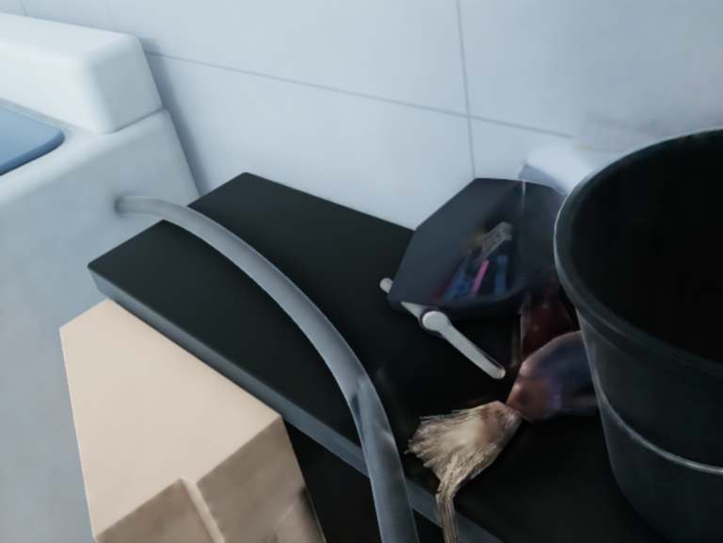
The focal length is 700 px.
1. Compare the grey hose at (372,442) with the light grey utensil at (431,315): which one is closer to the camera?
the grey hose
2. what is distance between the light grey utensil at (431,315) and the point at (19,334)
approximately 62.8 centimeters
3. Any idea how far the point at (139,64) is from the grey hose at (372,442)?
approximately 69.4 centimeters
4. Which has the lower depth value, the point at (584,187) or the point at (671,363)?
the point at (671,363)
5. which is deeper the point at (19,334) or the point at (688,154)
the point at (19,334)
